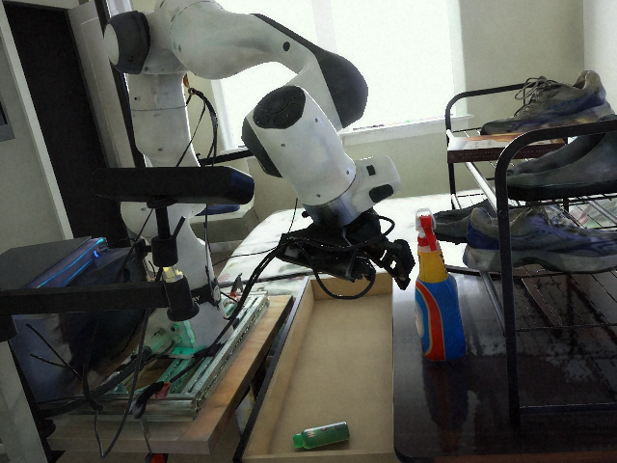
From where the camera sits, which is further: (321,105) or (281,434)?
(281,434)

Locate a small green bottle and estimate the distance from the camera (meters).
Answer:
(332, 433), 0.948 meters

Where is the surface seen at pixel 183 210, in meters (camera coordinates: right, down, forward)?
(-0.257, -0.043, 1.101)

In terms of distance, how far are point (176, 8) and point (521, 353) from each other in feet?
2.633

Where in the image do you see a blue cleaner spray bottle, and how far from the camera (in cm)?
[432, 287], 90.3 cm

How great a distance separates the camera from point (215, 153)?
1.120 metres

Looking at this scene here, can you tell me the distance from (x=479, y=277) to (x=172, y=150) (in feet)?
2.463

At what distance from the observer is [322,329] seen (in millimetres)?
1397

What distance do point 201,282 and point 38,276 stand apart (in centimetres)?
35.4

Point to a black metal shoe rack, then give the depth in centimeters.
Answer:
(515, 411), 74.1 centimeters

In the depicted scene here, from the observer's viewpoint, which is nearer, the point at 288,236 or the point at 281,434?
the point at 288,236

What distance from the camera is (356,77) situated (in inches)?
27.71

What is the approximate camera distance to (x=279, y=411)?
41.88 inches

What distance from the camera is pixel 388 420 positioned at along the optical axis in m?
0.996

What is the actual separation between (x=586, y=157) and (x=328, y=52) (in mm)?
356

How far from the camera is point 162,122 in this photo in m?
1.049

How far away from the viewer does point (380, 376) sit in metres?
1.139

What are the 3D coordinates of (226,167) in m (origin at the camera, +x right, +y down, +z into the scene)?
(-0.070, -0.054, 0.452)

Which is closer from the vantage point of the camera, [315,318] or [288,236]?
[288,236]

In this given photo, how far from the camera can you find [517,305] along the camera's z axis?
3.589ft
